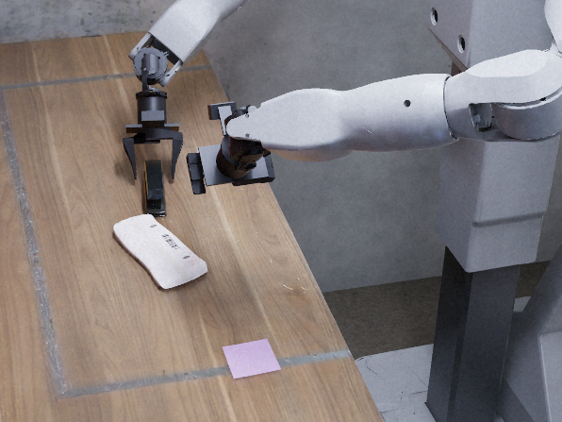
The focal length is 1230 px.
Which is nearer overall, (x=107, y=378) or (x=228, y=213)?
(x=107, y=378)

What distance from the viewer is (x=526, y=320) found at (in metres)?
2.70

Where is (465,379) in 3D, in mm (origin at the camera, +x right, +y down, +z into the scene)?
(395, 360, 2630)

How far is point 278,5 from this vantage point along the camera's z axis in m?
3.03

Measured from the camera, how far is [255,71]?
3.11 m

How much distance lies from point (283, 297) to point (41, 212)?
514 mm

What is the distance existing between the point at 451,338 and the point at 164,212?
710 mm

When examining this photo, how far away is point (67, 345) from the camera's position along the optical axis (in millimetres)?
1974

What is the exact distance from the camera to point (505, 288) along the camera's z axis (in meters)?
2.52

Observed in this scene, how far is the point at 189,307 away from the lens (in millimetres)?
2066

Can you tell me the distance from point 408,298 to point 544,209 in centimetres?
118.3

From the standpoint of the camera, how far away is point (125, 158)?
2.47 meters

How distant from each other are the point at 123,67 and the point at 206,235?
0.71 m

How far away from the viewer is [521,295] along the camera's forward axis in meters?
3.57

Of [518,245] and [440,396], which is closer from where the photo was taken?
[518,245]

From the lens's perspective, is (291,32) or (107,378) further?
(291,32)

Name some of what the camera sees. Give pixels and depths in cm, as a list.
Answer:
- purple sticky note [244, 363]: 194.4 cm
- black stapler [153, 174]: 231.3 cm

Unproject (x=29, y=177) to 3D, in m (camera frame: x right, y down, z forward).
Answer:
(-0.490, -0.064, 2.394)
